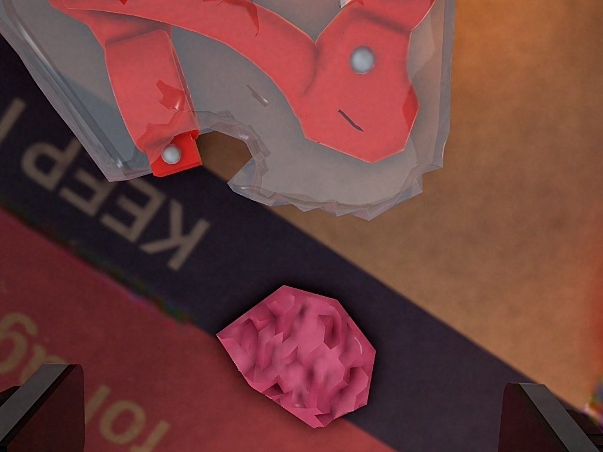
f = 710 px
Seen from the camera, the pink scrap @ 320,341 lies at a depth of 26.2 centimeters.
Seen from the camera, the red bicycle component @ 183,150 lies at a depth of 22.6 centimeters.
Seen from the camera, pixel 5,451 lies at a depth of 10.8 centimeters.
